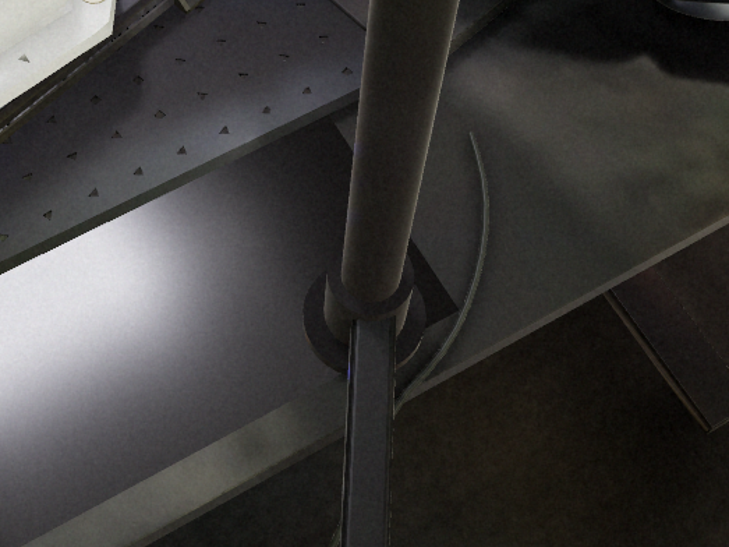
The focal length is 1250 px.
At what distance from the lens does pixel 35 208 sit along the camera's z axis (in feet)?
2.093

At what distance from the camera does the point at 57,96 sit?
0.664 metres

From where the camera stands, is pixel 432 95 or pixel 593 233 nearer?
pixel 432 95

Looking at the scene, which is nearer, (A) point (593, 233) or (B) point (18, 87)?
(B) point (18, 87)

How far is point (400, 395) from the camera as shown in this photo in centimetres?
61.6

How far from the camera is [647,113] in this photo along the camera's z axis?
698 millimetres

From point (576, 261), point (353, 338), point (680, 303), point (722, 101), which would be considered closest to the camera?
point (353, 338)

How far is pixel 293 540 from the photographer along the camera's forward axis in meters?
1.446

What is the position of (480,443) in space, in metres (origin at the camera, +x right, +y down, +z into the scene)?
(0.138, 0.202, 1.507)

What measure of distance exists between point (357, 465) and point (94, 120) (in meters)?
0.242

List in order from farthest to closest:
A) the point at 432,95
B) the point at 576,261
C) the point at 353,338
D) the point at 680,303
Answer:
the point at 680,303 > the point at 576,261 > the point at 353,338 > the point at 432,95

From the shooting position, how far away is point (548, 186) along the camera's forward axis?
0.675m

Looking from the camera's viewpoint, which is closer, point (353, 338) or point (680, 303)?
point (353, 338)

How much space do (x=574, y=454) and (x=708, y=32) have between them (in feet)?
2.830

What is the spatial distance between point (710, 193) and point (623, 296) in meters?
0.873

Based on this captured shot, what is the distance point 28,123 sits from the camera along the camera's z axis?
65.9cm

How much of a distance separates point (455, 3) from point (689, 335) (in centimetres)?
120.8

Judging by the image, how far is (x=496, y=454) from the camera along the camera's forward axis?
4.930 ft

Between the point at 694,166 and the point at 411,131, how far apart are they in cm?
29.4

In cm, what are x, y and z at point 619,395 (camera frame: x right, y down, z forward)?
(31.2, 14.9, 154.2)

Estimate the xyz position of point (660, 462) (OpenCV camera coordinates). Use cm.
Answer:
(35.3, 22.5, 151.0)

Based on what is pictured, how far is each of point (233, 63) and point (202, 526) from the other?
87.3 cm

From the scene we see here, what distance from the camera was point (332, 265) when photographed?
0.585 m
